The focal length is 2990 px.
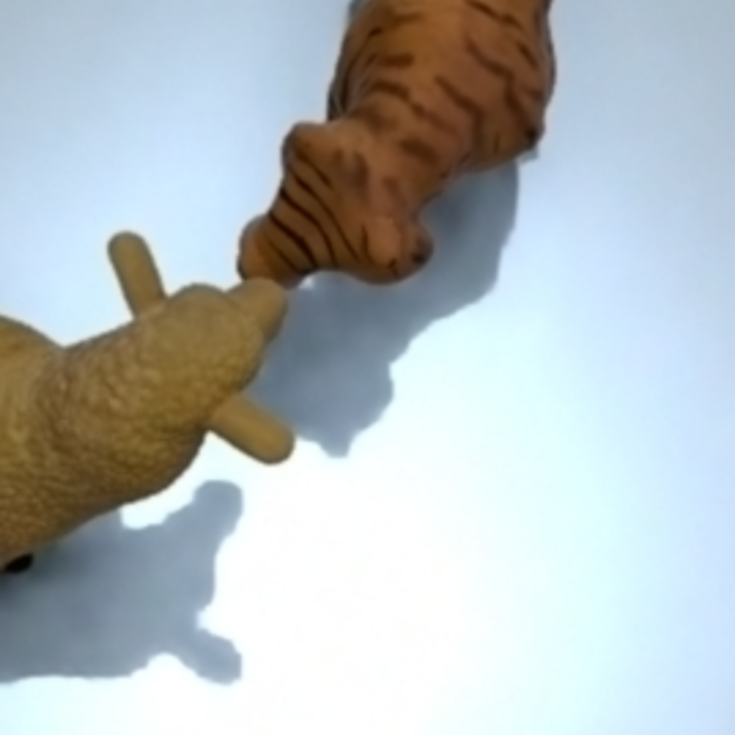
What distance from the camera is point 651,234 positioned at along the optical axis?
39.5cm

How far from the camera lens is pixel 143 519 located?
1.243 feet

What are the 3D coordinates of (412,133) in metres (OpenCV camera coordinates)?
(0.005, -0.027, 0.341)

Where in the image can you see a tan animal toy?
(26, 470)

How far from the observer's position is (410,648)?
37.7cm

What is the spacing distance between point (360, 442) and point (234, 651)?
32 millimetres

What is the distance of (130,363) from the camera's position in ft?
1.045

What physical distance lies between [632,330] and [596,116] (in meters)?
0.030

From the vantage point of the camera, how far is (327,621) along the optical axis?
37.7 cm

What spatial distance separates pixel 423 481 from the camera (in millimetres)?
383

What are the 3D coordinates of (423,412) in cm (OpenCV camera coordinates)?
(0.7, 0.6, 38.6)

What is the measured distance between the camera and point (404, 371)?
38.7 cm

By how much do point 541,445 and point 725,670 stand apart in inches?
1.47

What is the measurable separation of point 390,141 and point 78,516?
0.055 meters

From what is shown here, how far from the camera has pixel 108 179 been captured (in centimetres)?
39.1
